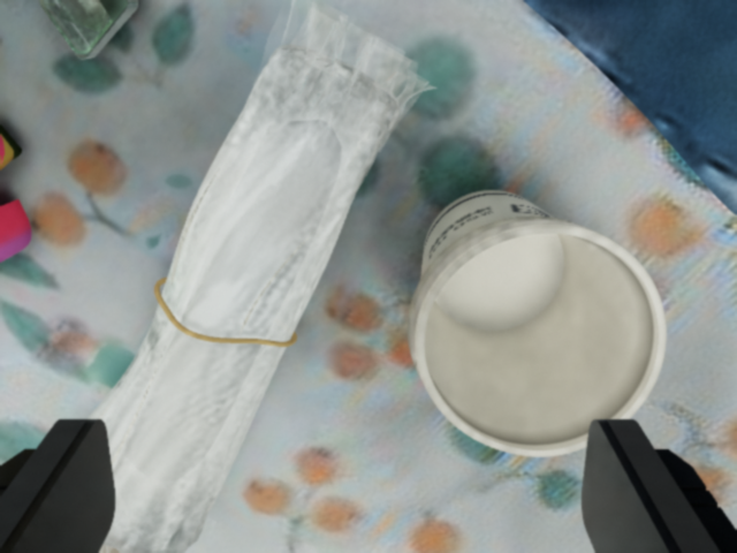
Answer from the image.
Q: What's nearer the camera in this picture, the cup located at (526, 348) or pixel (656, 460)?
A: pixel (656, 460)
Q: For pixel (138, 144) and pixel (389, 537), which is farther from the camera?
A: pixel (389, 537)
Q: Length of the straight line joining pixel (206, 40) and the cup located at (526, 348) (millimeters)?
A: approx. 170 mm
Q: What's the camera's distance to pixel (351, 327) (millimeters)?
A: approx. 324 mm
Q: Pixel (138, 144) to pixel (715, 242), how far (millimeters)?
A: approx. 234 mm
